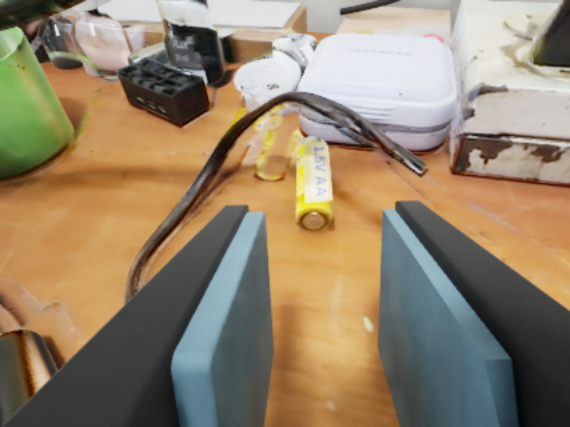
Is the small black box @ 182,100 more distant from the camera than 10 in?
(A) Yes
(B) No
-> (B)
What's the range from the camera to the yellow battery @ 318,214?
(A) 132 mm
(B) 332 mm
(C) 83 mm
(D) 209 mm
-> (A)
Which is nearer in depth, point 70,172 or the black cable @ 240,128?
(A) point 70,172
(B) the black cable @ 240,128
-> (B)
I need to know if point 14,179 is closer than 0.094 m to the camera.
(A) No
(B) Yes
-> (A)
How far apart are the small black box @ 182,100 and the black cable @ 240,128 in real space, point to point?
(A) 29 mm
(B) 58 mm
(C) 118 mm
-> (B)
